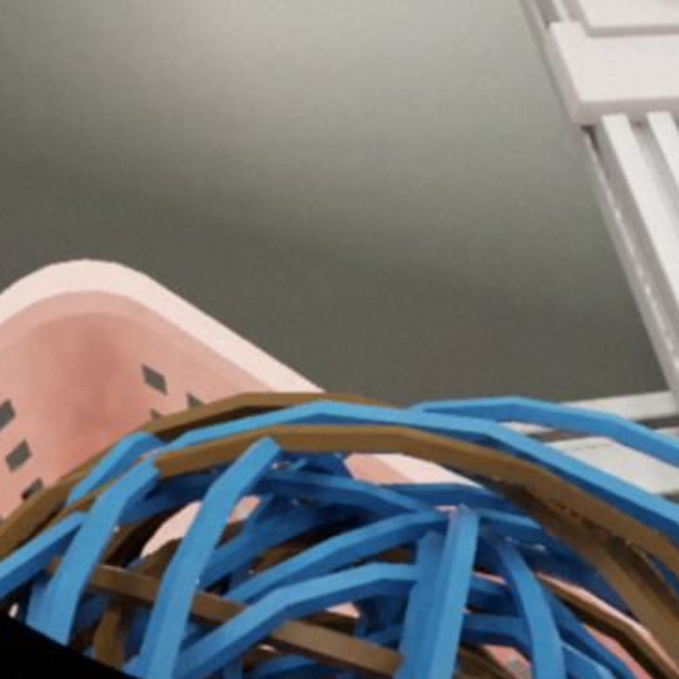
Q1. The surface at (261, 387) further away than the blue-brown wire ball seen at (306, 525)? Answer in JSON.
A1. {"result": true}

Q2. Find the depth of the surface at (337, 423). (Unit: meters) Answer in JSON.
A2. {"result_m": 0.086}

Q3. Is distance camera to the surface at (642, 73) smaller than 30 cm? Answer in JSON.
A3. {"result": false}

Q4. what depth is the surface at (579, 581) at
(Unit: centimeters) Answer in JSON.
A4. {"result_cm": 9.5}

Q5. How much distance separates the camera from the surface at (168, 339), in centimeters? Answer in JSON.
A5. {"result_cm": 29.2}

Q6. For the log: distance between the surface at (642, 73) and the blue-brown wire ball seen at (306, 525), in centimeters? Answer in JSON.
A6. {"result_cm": 37.1}

